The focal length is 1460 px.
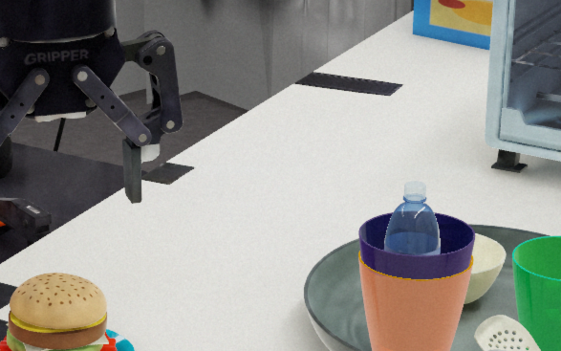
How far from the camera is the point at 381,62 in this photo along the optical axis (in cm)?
169.1

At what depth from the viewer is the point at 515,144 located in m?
1.334

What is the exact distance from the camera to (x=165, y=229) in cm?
124.2

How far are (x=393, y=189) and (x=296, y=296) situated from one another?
0.239 m

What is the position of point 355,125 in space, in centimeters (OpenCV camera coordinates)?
(7.6, -5.0, 148.9)

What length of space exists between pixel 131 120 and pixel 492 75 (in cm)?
52.5

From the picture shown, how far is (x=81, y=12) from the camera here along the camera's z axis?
0.827 metres

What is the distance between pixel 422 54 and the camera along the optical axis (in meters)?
1.724

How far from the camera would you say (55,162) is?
4.939 ft

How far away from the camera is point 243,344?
1.049 meters

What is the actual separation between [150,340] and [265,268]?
0.150 m

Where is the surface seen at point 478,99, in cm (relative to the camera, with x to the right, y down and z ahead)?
(21.1, -8.0, 156.8)

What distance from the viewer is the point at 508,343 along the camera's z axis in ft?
3.113

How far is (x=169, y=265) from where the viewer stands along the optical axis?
46.23 inches

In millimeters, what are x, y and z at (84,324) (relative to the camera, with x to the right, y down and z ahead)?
(-131, 100, 971)
